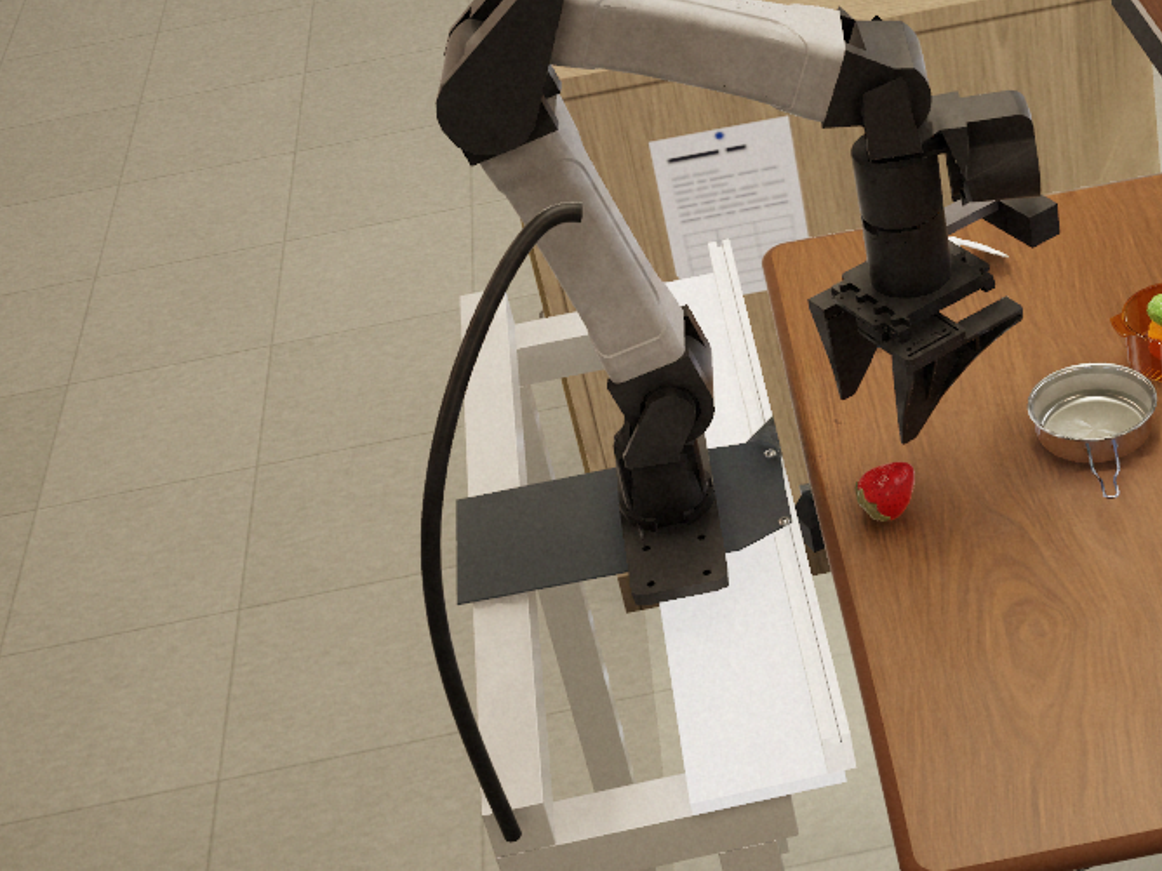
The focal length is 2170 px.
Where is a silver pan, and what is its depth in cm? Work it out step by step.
Location: (1091, 423)
Edges: (1031, 389), (1141, 444)
Apparent size = sqrt((1141 - 1031)**2 + (444 - 389)**2) = 123 px
True size ~ 9.5 cm
Depth = focal length * true size / apparent size = 2170 * 9.5 / 123 = 167.6 cm
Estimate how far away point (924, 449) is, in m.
1.643
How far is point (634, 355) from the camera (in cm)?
148.2
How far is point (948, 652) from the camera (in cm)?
145.8
